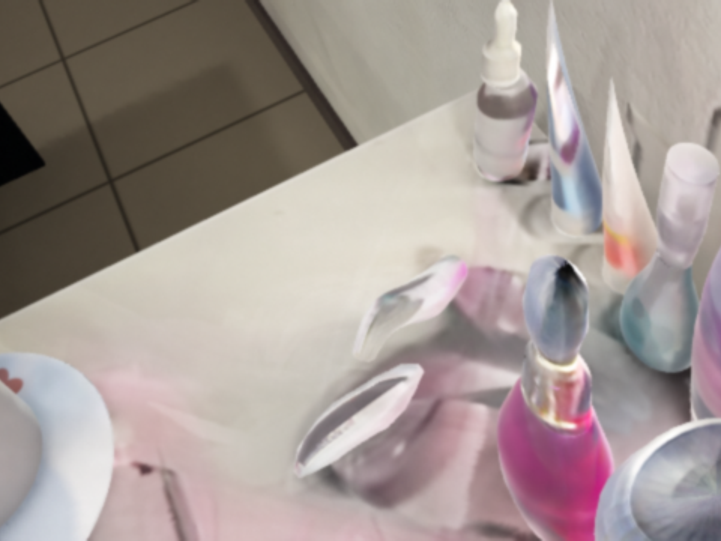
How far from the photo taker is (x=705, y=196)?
291 millimetres

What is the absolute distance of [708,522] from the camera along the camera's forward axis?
0.18 metres

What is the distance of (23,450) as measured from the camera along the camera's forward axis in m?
0.40

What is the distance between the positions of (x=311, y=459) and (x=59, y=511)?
0.14 metres

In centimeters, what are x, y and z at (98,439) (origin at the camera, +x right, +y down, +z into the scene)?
(-13.1, 8.4, 42.0)

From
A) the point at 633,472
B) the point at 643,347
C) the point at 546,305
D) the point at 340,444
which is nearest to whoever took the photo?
the point at 633,472

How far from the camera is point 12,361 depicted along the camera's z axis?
1.506 ft

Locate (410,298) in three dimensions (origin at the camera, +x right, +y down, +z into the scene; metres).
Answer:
(0.023, 0.013, 0.375)

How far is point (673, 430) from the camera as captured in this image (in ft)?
0.63

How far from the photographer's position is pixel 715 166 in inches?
11.37

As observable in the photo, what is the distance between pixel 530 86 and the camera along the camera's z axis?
0.42 m

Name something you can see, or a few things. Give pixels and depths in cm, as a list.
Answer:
- teal perfume bottle (664, 304): 34.7 cm
- dropper bottle (500, 68): 40.3 cm
- small oval utensil (338, 436): 33.8 cm

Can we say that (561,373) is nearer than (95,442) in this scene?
Yes

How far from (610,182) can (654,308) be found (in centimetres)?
5.9

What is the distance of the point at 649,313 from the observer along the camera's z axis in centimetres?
35.5

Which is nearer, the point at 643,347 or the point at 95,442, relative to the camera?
the point at 643,347

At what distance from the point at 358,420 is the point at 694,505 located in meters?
0.18

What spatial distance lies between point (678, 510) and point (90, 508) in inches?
11.89
